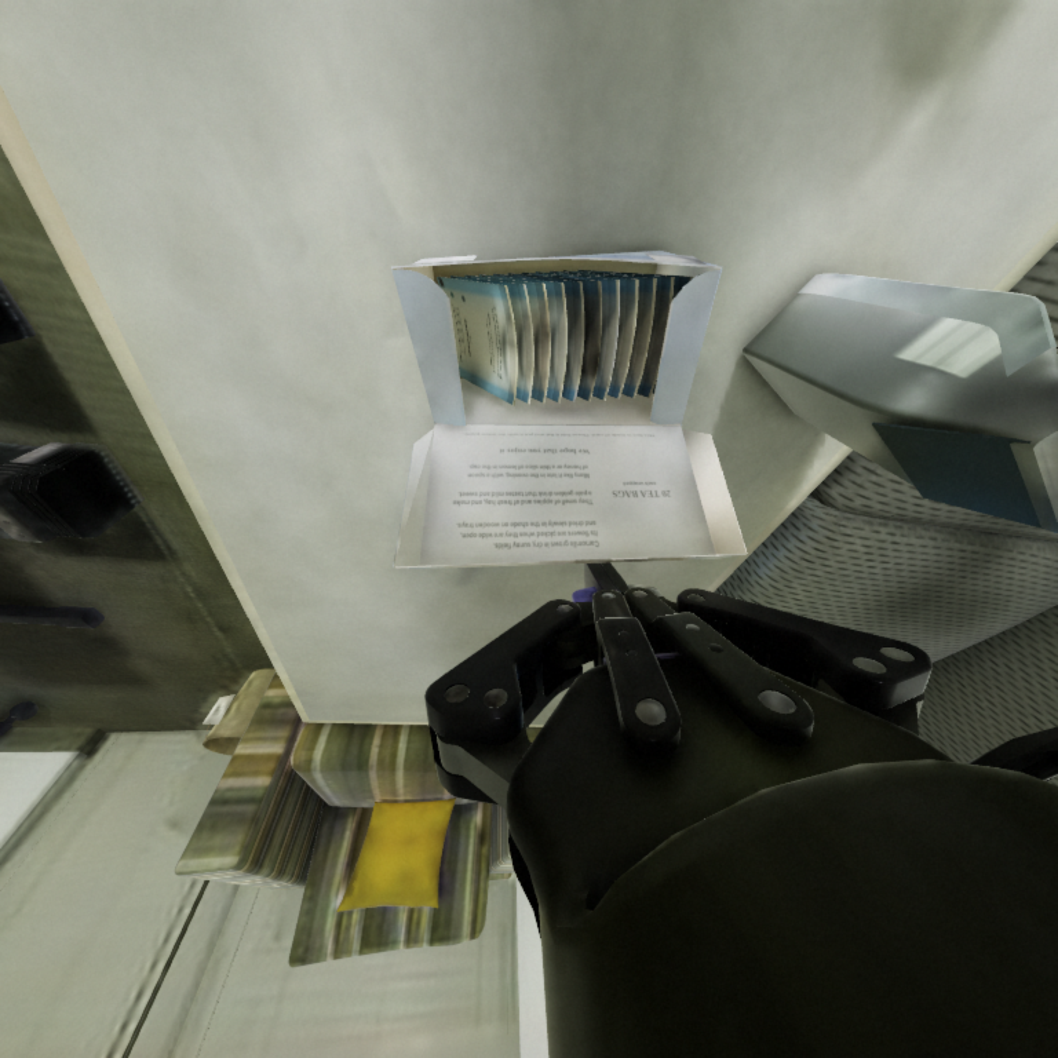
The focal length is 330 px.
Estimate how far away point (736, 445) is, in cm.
28.0
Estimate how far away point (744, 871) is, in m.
0.030
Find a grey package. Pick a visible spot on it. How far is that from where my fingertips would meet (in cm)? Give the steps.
Where the fingertips would meet: at (597, 580), depth ≈ 16.8 cm
Grey package: at (934, 357), depth ≈ 13.3 cm
Ahead = object depth − fingertip depth = 13.3 − 16.8 = -3.5 cm
Right of the fingertips ≈ 13.0 cm
Down from the fingertips ≈ -9.5 cm
Total distance = √(ahead² + right² + down²) = √((-3.5)² + 13.0² + (-9.5)²) = 16.5 cm
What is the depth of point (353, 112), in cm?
15.1
